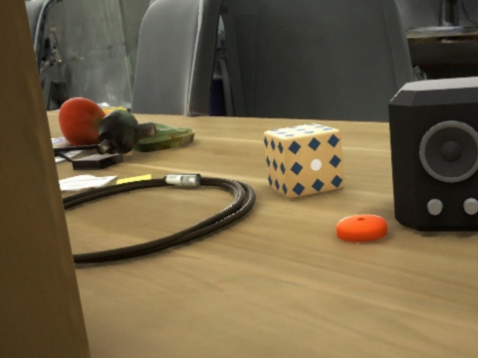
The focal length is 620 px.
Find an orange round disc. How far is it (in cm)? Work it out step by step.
Pixel: (369, 230)
Edges: (336, 230), (387, 226)
Size in pixels = √((387 - 336)² + (230 - 226)²) = 51 px
Real size ≈ 3.6 cm
Distance from the camera = focal length · real size / size in pixels = 620 · 3.6 / 51 = 43.8 cm
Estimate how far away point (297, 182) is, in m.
0.546
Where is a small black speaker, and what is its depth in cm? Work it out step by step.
Pixel: (431, 138)
Edges: (453, 78), (453, 231)
Size in pixels = 231 - 78 = 153 px
Real size ≈ 10.9 cm
Distance from the camera = focal length · real size / size in pixels = 620 · 10.9 / 153 = 44.2 cm
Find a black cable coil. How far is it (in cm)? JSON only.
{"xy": [228, 184], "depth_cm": 59.9}
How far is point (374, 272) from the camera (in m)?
0.375
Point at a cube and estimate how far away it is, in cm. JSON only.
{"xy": [318, 150], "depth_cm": 54.8}
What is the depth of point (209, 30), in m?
1.175
